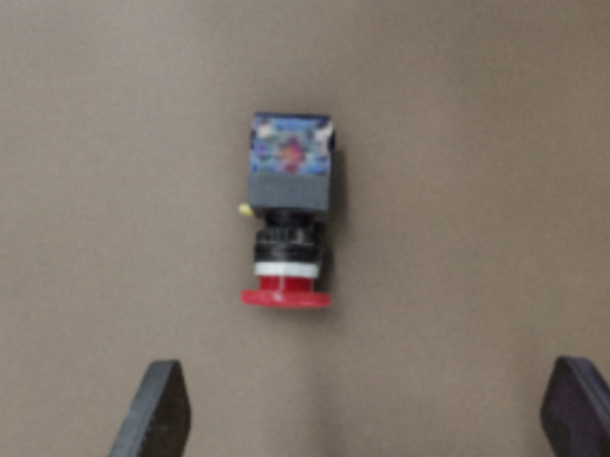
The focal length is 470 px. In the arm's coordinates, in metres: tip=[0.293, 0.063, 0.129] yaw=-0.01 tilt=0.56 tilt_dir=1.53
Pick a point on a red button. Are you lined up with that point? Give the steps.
Red button: at (295, 193)
Spot straight below the gripper: (339, 315)
Error right in the picture ≈ -0.020 m
Error up in the picture ≈ 0.051 m
Picture right, in the arm's axes = (cos(yaw), sin(yaw)) = (cos(-0.01), sin(-0.01)) = (1.000, -0.010)
Picture up, in the arm's axes = (-sin(yaw), cos(yaw)) = (0.010, 1.000)
Move = error right * picture right + error up * picture up = -0.020 * (1.000, -0.010) + 0.051 * (0.010, 1.000) = (-0.019, 0.051) m
Target = tip + move = (0.293, 0.063) + (-0.019, 0.051) = (0.274, 0.114) m
Length of the move = sqrt((-0.019)^2 + 0.051^2) = 0.054 m
Lined up (within 0.02 m)? 0.054 >= 0.02, so no
